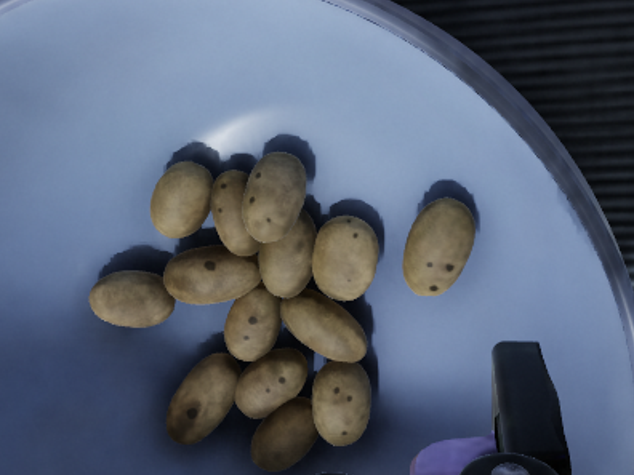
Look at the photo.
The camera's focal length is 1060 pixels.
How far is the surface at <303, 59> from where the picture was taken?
22.3 centimeters

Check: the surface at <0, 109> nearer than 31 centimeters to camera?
yes

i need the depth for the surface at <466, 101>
20.7 centimeters

